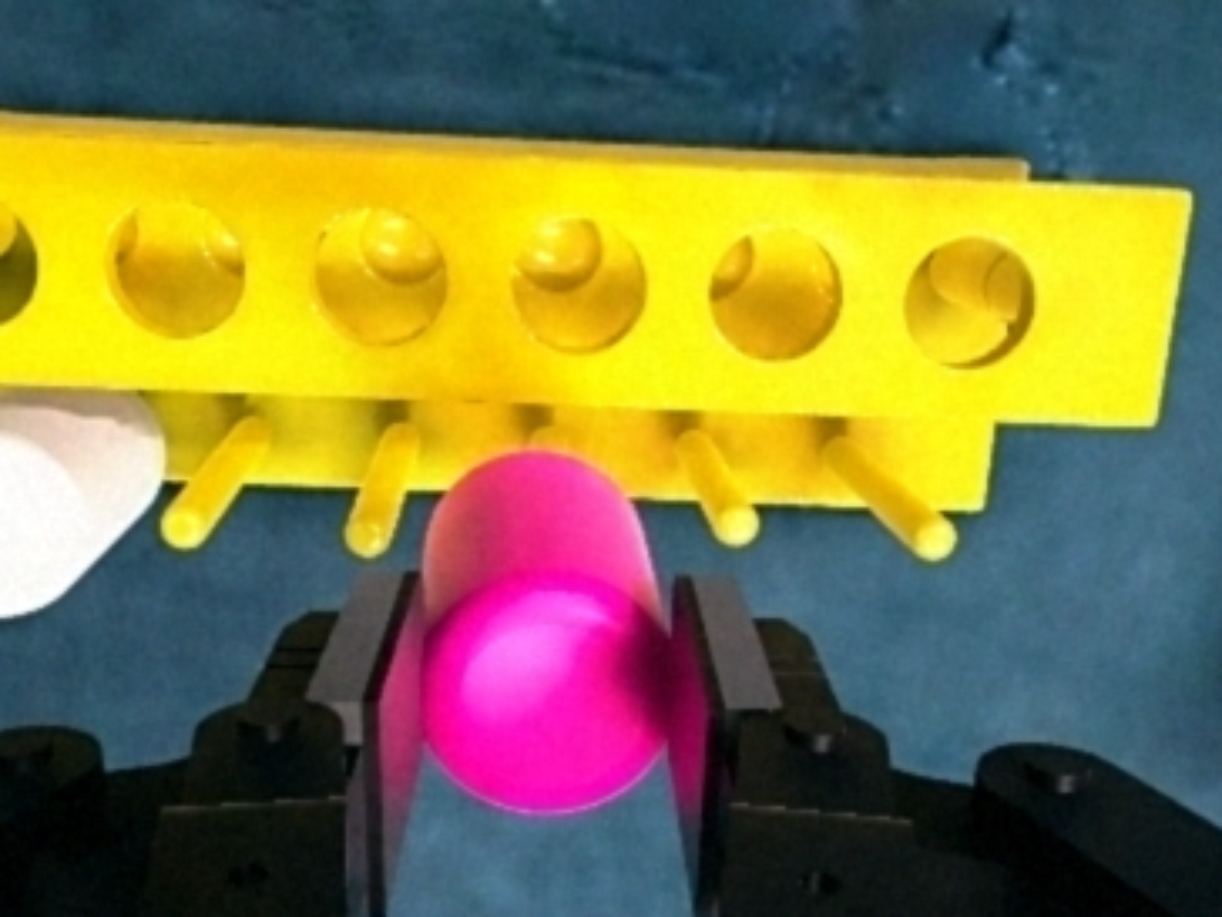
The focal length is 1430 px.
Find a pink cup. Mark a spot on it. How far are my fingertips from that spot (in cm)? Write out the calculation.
Where the fingertips would meet: at (547, 676), depth: about 15.6 cm
Pink cup: at (595, 653), depth: about 15.4 cm
Forward = object depth - fingertip depth = 15.4 - 15.6 = -0.2 cm
Right of the fingertips: about 0.5 cm
Down from the fingertips: about -0.3 cm
Straight-line distance = sqrt(forward^2 + right^2 + down^2) = sqrt((-0.2)^2 + 0.5^2 + (-0.3)^2) = 0.6 cm
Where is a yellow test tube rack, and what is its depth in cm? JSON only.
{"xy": [307, 243], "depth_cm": 22.5}
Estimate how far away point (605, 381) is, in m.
0.23
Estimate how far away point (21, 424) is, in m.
0.24
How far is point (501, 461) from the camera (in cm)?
19.8
